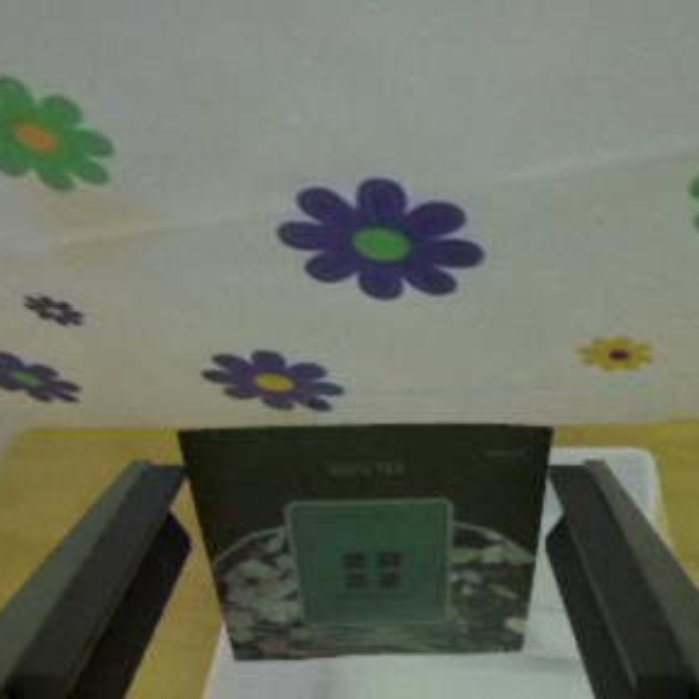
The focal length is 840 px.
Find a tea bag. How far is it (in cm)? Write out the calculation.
Position in the image: (403, 519)
Edges: (204, 545), (540, 536)
Size in pixels = √((540 - 204)² + (545 - 536)²) = 336 px
True size ≈ 7.9 cm
Depth = focal length × true size / size in pixels = 840 × 7.9 / 336 = 19.8 cm
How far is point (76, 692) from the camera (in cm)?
12.7
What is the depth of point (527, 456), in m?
0.18
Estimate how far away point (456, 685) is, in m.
0.35
